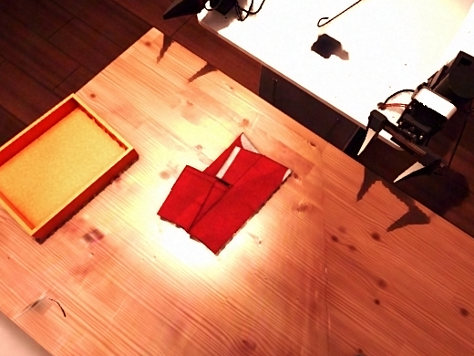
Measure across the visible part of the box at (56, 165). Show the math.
Real span ≈ 21.7 cm
Opposite edges: (24, 129), (86, 200)
Apparent span = √((86 − 24)² + (200 − 129)²) = 94 px
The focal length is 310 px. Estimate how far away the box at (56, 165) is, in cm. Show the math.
Depth = focal length × real span / apparent span = 310 × 21.7 / 94 = 71.6 cm
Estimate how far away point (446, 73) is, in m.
0.601
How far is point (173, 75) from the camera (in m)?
0.823
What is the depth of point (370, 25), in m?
0.893
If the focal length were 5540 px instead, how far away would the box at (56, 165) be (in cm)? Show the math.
Depth = focal length × real span / apparent span = 5540 × 21.7 / 94 = 1278.9 cm
